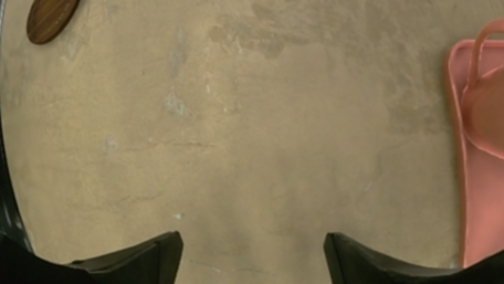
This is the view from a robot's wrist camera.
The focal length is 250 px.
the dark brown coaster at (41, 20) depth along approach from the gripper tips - 5.6 inches
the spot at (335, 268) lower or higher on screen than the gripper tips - lower
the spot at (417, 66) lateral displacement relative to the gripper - 5.2 inches to the right
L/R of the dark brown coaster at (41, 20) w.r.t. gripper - left
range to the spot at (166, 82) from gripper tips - 5.0 inches
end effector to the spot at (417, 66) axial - 4.0 inches
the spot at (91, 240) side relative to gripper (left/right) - left
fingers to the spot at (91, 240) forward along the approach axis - 0.9 inches
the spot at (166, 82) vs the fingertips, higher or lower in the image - higher
